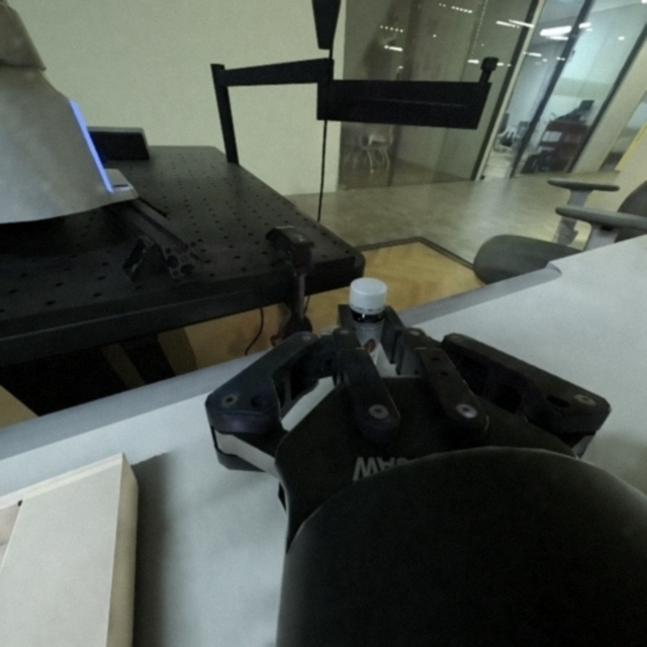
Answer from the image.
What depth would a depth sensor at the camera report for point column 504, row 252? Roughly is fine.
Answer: Roughly 1.10 meters.
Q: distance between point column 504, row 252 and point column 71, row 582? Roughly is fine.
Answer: Roughly 1.37 meters.
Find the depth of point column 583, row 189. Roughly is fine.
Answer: Roughly 1.08 meters.
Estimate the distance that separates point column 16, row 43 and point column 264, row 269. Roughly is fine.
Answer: Roughly 0.25 meters.
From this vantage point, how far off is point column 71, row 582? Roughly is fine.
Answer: Roughly 0.09 meters.
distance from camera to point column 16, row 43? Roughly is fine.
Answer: Roughly 0.20 meters.
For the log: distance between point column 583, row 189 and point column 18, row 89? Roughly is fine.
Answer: Roughly 1.61 meters.
